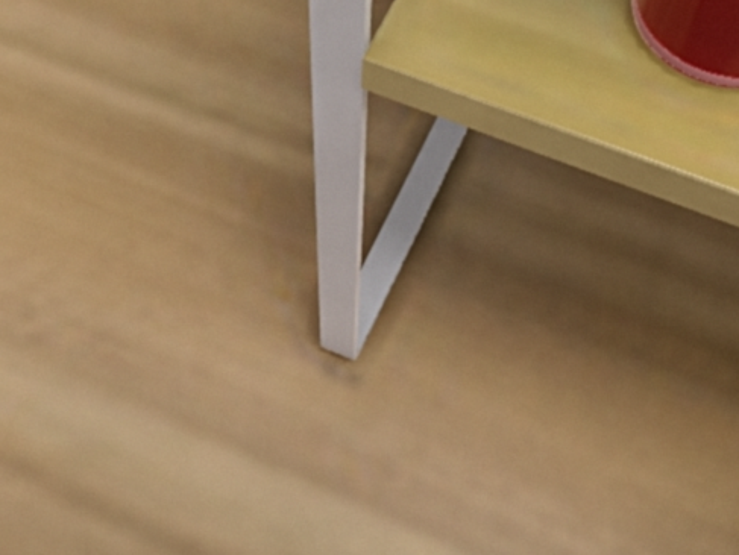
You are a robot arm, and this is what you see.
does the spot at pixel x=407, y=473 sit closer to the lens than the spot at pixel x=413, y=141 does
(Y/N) Y
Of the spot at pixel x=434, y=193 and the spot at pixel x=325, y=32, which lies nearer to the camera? the spot at pixel x=325, y=32
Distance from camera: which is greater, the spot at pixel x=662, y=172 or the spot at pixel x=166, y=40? the spot at pixel x=166, y=40
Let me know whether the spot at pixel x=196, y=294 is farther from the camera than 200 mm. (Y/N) Y
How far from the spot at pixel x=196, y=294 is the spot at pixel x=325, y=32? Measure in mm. roughly 181 mm
